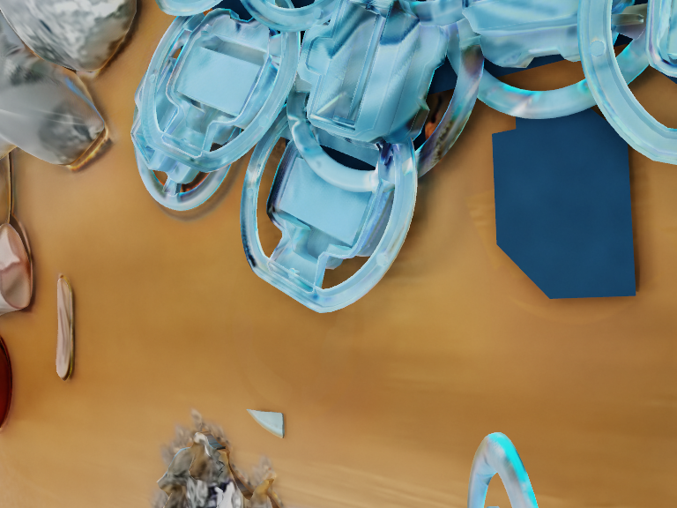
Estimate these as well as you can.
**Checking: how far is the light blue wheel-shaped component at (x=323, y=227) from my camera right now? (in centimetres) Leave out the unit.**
36.6

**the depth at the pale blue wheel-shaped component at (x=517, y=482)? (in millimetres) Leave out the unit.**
185

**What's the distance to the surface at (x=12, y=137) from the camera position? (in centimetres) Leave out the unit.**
55.3

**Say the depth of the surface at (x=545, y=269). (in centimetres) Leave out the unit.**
30.1

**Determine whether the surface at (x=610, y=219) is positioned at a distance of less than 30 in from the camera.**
yes

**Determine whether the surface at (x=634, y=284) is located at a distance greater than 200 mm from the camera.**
yes

